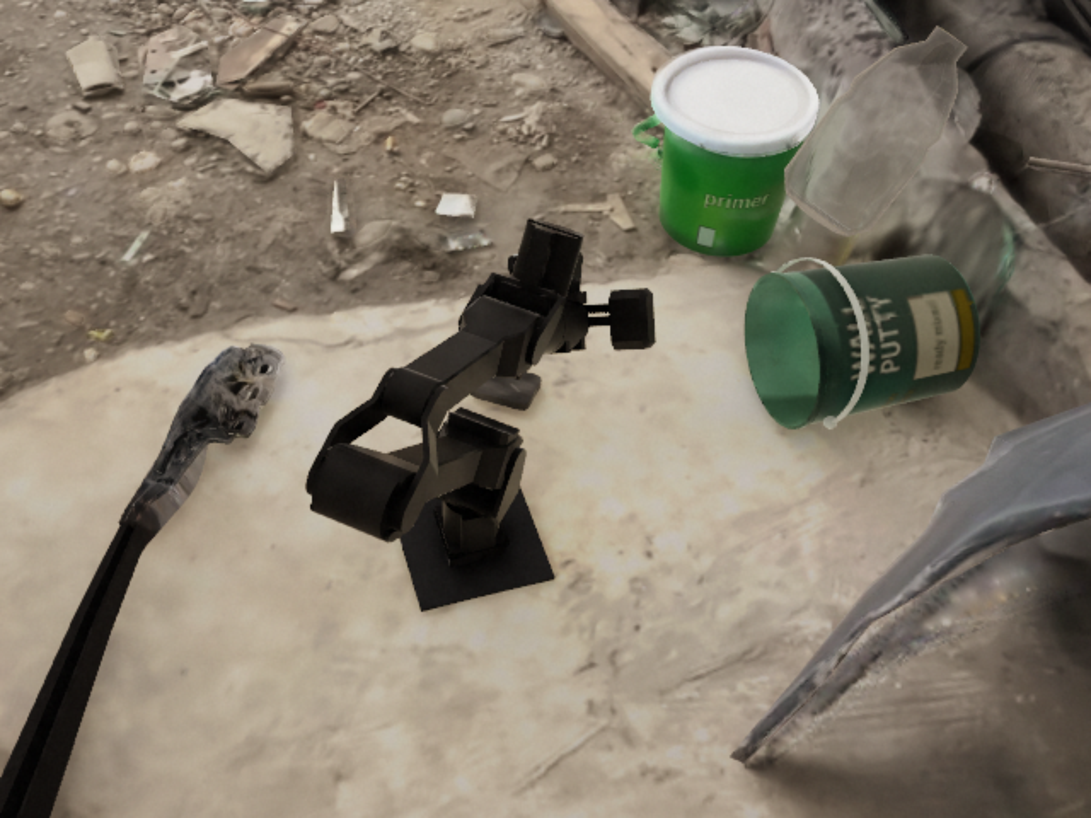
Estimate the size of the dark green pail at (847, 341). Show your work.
Real size: about 26.4 cm
Edges: (745, 345), (979, 338)
Size in pixels = sqrt((979 - 745)^2 + (345 - 338)^2) = 234 px
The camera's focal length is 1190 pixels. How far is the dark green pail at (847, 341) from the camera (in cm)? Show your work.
Depth = focal length * real size / size in pixels = 1190 * 26.4 / 234 = 134.3 cm
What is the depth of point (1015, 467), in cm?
95.4
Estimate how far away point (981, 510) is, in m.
0.93
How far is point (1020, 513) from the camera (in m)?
0.90
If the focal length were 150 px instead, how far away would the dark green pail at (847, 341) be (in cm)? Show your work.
Depth = focal length * real size / size in pixels = 150 * 26.4 / 234 = 16.9 cm
